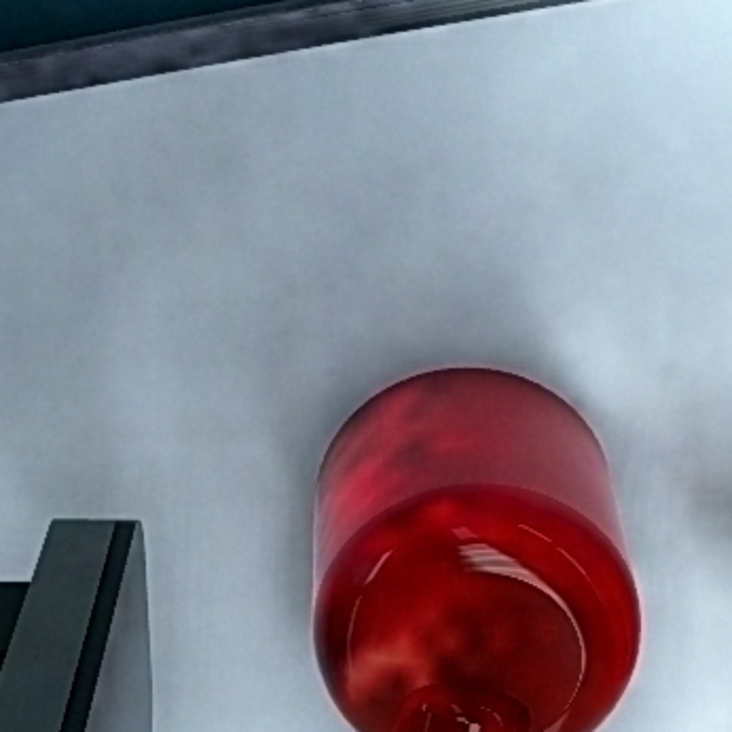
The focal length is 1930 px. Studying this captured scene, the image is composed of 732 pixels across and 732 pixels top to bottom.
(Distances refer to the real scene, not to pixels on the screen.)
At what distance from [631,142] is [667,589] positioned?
42 mm

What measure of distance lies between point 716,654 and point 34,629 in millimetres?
72

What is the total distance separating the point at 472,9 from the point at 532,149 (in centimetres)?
1.3

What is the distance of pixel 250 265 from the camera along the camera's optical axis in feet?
0.534

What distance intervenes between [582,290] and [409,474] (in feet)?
0.083

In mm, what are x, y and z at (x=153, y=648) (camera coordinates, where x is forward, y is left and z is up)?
(177, 20, -26)

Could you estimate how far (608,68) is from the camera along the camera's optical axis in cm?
15.7

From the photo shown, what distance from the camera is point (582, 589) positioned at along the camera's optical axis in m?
0.144

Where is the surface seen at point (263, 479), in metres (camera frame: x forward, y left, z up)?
(0.171, 0.009, -0.010)

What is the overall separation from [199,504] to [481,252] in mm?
34

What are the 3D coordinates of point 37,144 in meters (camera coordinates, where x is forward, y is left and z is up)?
(0.159, 0.027, 0.018)

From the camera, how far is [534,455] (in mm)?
152

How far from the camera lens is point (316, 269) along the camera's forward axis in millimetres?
163

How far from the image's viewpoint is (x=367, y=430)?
16.2cm

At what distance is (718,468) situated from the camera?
17.0 cm

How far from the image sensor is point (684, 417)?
0.168m

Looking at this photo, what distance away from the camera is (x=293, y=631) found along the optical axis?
17.6cm
